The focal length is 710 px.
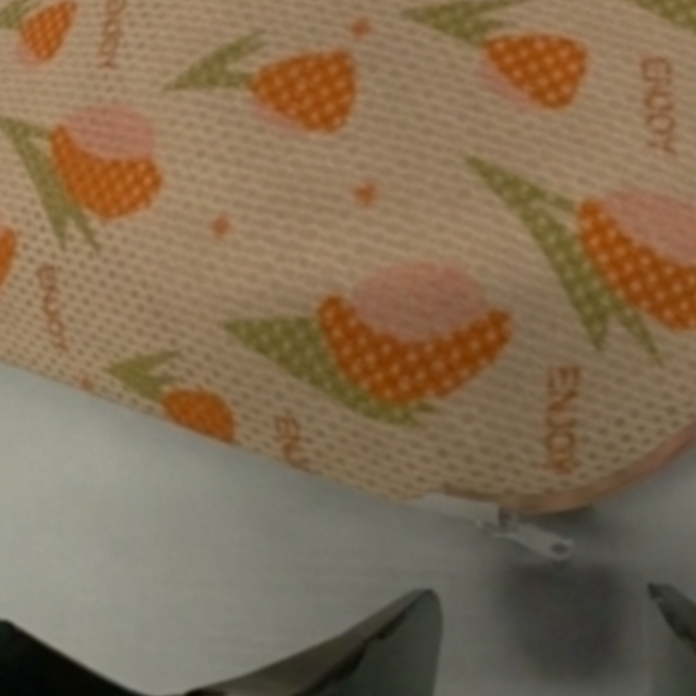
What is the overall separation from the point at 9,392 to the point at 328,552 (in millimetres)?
115

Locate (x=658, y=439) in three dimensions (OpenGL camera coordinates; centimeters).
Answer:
(5.9, -1.7, -12.6)

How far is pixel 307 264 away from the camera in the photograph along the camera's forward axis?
134 millimetres

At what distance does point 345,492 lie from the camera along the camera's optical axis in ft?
0.57

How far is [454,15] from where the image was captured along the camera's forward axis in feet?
0.43

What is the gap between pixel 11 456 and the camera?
0.21 meters

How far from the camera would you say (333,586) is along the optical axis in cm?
17.3

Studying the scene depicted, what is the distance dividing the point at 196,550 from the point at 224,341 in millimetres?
71

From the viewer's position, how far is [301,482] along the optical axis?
17.9 cm

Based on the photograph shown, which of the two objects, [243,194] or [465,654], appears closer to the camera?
[243,194]

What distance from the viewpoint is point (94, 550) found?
195mm

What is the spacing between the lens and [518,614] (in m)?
0.16

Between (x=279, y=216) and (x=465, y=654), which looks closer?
(x=279, y=216)

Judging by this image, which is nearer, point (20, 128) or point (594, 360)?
point (594, 360)

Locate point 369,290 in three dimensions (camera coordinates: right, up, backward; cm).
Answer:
(0.4, 1.0, -13.0)

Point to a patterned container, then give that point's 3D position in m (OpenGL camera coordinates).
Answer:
(150, 111), at (-0.044, 0.051, -0.146)

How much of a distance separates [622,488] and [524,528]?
0.072ft

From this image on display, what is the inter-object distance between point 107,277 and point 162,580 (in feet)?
0.28
